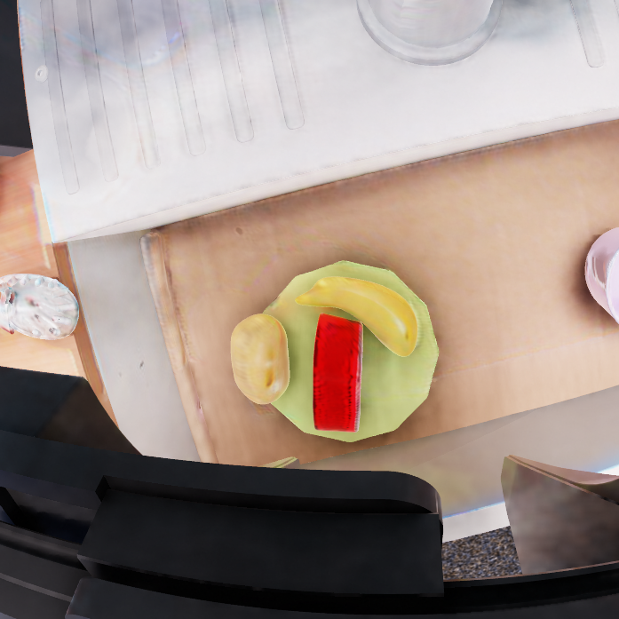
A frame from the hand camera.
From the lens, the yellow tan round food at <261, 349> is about 25.0 centimeters away.
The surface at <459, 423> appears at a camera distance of 27.4 centimeters.
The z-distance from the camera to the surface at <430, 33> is 13.6 centimeters.
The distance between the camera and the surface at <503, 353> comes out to 26.3 centimeters.
